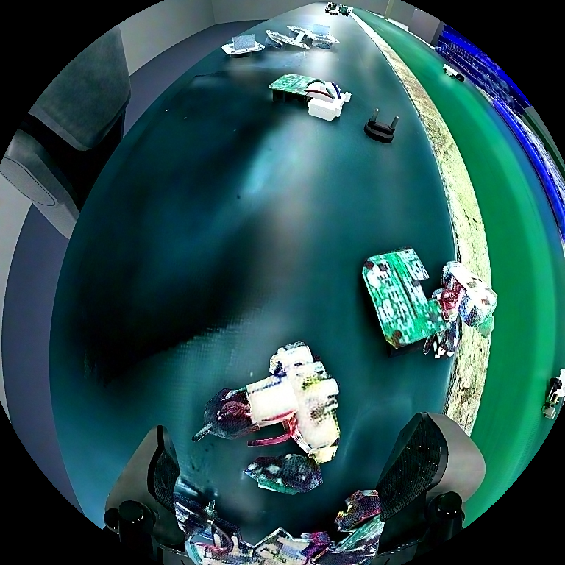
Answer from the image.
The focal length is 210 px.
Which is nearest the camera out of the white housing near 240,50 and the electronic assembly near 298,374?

the electronic assembly

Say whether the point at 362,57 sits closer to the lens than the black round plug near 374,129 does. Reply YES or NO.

NO

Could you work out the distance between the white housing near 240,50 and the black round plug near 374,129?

24.8cm

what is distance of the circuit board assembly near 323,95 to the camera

13.4cm

